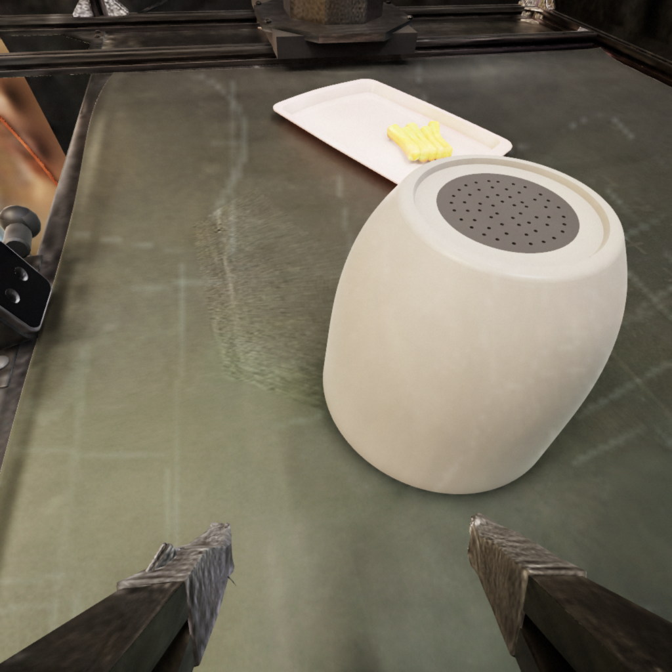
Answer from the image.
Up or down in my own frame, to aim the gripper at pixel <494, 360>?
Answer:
up
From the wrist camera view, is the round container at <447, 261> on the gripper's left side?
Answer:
nope
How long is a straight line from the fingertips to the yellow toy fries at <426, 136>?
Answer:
about 377 mm
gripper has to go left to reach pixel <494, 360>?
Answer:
nope
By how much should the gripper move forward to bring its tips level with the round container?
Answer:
about 33 mm
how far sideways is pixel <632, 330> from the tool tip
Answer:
right: 183 mm
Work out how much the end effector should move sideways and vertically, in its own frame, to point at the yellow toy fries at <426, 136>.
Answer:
right: 83 mm; up: 147 mm
